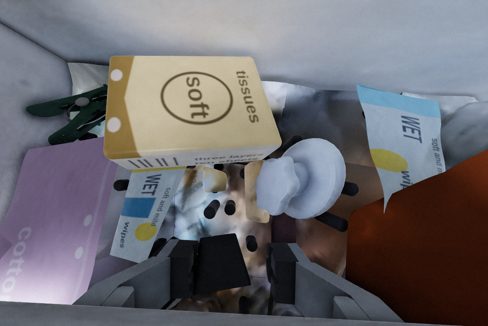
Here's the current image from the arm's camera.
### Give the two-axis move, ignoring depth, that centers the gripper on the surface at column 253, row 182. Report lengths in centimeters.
right by 1.2 cm and up by 3.7 cm

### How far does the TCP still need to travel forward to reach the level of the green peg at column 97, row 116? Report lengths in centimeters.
1.0 cm

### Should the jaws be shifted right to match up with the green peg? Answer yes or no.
no

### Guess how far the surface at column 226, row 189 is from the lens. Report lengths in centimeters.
11.4 cm

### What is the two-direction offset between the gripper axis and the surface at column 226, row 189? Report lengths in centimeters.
left by 0.5 cm and up by 2.8 cm

